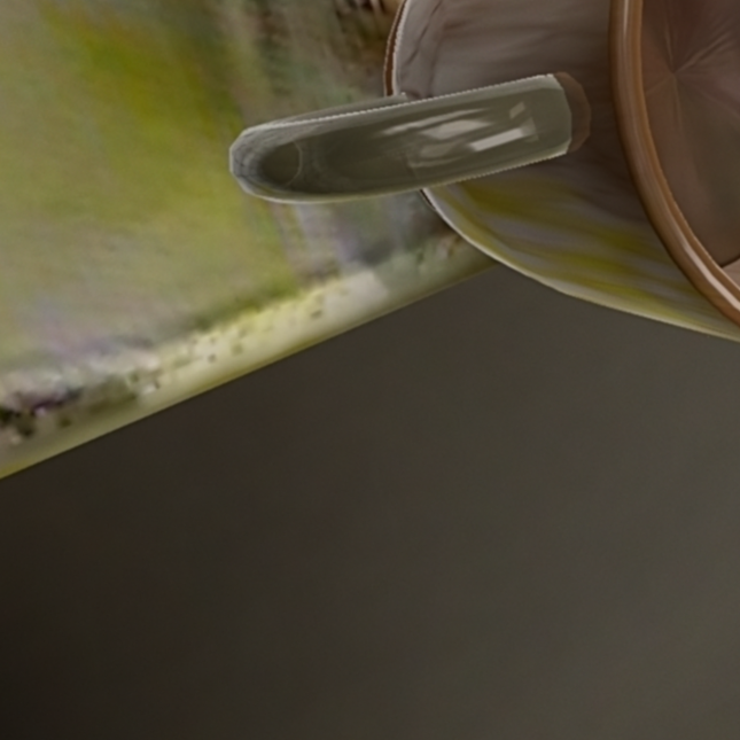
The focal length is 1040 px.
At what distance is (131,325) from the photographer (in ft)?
0.619

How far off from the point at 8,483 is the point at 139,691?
0.741ft

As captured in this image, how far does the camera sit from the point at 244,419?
0.972 metres

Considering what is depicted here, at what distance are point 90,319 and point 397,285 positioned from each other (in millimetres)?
57

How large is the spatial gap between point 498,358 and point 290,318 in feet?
2.800

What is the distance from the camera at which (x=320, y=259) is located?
0.646ft

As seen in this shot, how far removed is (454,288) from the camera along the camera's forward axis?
39.80 inches

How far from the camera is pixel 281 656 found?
103.0 cm

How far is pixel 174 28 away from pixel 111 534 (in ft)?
2.699

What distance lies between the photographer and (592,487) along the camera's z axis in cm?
110.4

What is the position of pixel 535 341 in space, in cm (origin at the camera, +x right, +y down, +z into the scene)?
(16.8, -3.0, 105.0)

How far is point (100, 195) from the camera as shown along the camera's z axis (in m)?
0.183

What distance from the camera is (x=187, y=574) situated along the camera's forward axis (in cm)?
98.5

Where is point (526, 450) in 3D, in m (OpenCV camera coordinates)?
(0.160, 0.080, 1.070)
